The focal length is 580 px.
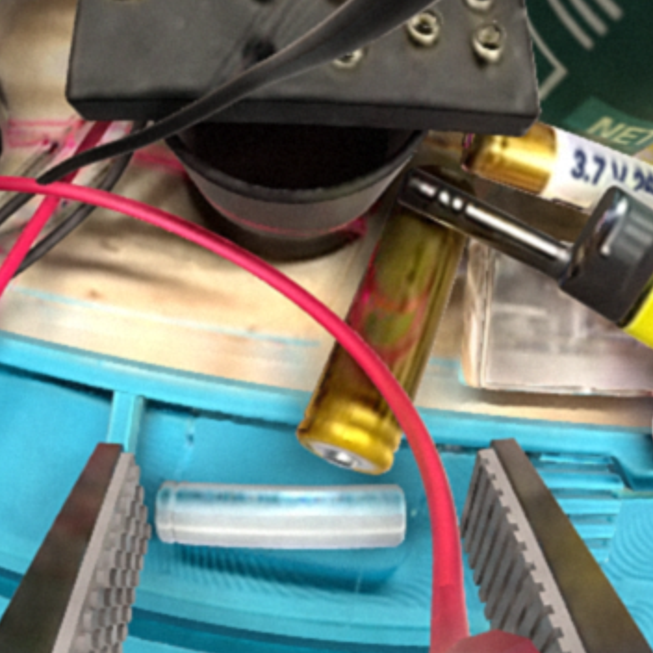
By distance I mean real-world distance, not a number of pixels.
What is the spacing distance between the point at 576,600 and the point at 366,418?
0.045 m

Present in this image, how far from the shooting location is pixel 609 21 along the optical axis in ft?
0.262

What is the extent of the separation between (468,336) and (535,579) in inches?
2.35

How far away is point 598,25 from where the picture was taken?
8.3cm

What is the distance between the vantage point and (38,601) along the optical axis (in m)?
0.065

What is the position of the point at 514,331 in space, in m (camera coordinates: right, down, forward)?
(0.043, 0.002, 0.127)

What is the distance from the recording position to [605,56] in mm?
88

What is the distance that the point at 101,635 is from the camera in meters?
0.070

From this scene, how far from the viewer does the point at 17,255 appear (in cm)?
10.4

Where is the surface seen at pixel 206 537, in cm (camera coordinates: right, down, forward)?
(-2.3, 4.2, 10.8)

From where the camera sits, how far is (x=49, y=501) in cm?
11.7

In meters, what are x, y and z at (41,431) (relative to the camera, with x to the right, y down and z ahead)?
(-0.063, 0.026, 0.118)

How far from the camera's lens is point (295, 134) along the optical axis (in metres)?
0.125

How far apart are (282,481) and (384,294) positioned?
0.047 meters

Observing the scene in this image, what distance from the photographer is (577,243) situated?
10.5 centimetres
